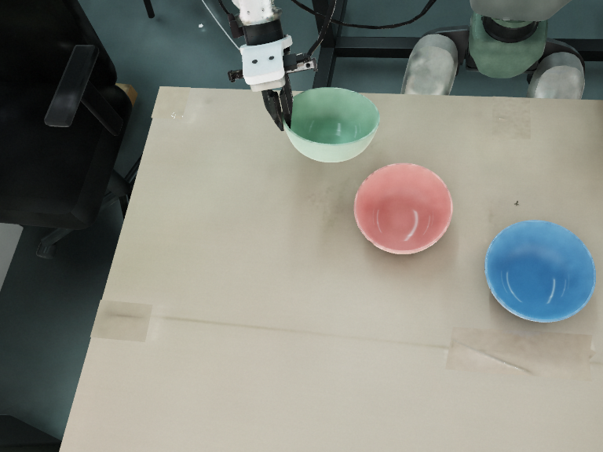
Seen from the camera, the pink bowl near (405,204) lies at a depth of 0.752 meters.
Relative to the camera, the green bowl near (323,128) sits at a depth of 0.759 meters.
The distance between the lens and the blue bowl near (544,263) is 0.685 meters.
Along the camera's viewing axis, the spot at pixel (527,57) is 0.900 meters out.
The vector from the green bowl near (323,128) to the spot at pixel (47,238) has a length of 1.234 meters.
The camera sees the spot at pixel (371,99) at a depth of 0.836 meters.
The camera depth at the spot at pixel (191,375) is 0.720 meters.
The camera sees the spot at pixel (345,414) at a depth of 0.666 meters.
